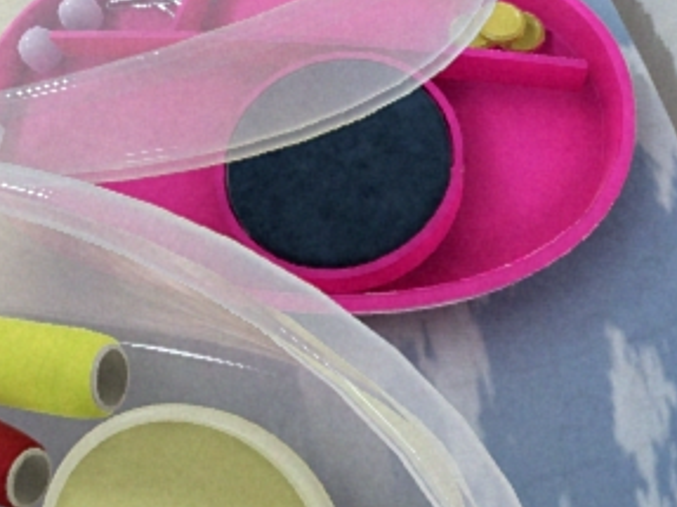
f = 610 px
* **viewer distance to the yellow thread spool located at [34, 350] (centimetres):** 9.1
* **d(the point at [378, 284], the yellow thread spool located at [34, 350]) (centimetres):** 5.8
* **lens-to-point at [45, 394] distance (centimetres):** 9.0
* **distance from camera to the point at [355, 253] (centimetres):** 9.3
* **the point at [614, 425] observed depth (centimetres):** 8.8
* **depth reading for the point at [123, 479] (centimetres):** 8.1
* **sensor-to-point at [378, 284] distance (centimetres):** 10.0
